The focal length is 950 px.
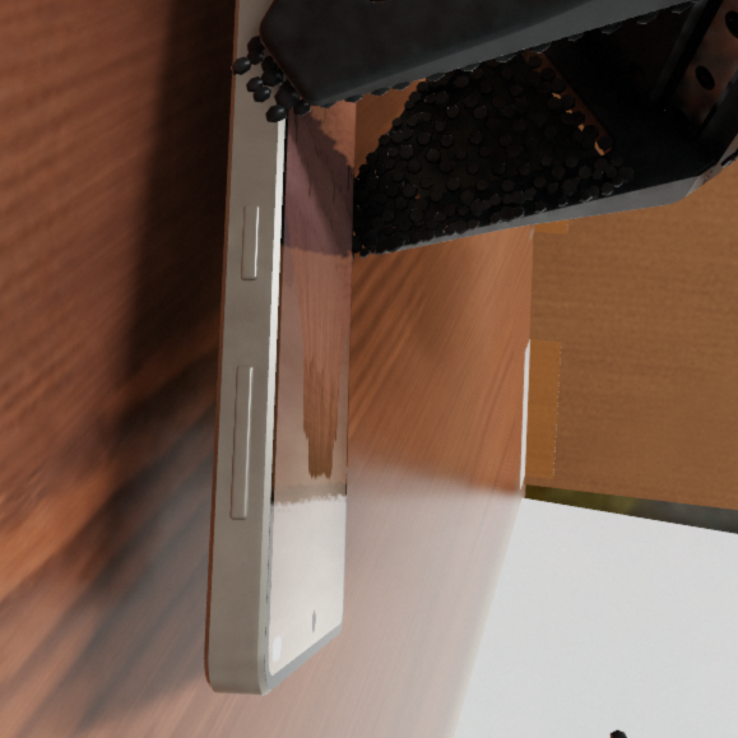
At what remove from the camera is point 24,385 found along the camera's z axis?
13.6 centimetres

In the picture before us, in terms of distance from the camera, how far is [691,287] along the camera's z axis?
0.615m

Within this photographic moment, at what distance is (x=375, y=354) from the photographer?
30.5 centimetres

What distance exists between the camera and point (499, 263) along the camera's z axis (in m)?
0.509

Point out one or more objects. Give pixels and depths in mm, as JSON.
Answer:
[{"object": "phone", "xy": [289, 597], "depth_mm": 142}]

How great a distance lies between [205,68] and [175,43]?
0.039ft

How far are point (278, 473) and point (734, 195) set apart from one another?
0.518 m

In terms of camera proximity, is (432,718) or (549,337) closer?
(432,718)

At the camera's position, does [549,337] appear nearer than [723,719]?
No

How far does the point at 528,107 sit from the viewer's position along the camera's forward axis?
0.213m

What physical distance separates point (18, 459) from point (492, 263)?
37.8cm

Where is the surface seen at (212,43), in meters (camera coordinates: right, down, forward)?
(-0.029, -0.061, 0.178)

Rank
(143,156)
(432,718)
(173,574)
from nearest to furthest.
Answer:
(143,156), (173,574), (432,718)

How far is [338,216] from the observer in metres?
0.189

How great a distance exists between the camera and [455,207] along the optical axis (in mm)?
211

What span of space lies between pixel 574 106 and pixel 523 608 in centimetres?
46.9

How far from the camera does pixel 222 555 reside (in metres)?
0.127

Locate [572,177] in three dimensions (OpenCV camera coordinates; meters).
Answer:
(0.045, -0.042, 0.211)
